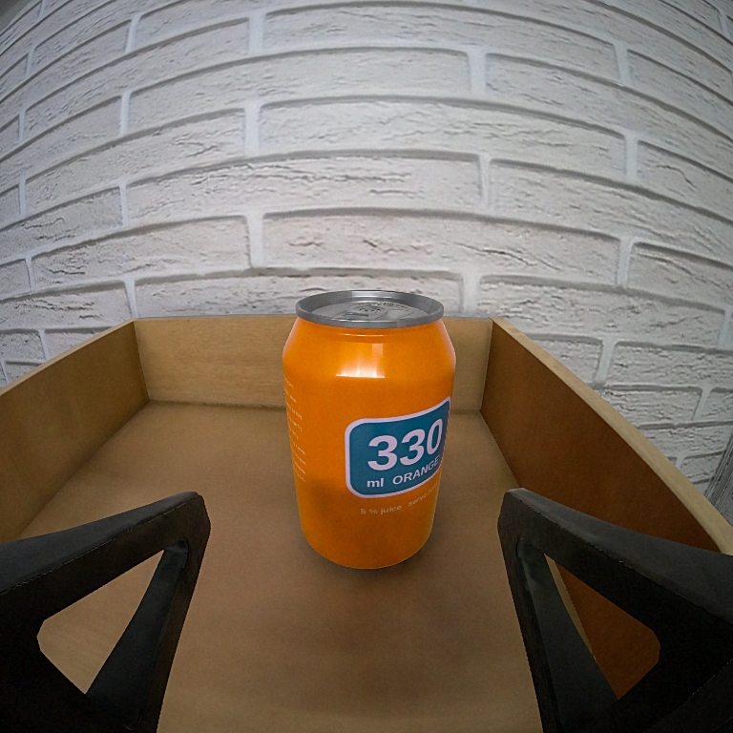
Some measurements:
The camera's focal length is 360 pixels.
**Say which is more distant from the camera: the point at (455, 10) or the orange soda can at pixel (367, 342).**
the point at (455, 10)

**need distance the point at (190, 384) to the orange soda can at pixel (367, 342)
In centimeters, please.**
It's about 23.7 cm.

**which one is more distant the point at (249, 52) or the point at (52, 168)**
It's the point at (52, 168).

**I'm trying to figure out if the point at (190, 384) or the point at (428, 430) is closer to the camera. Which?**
The closer one is the point at (428, 430).

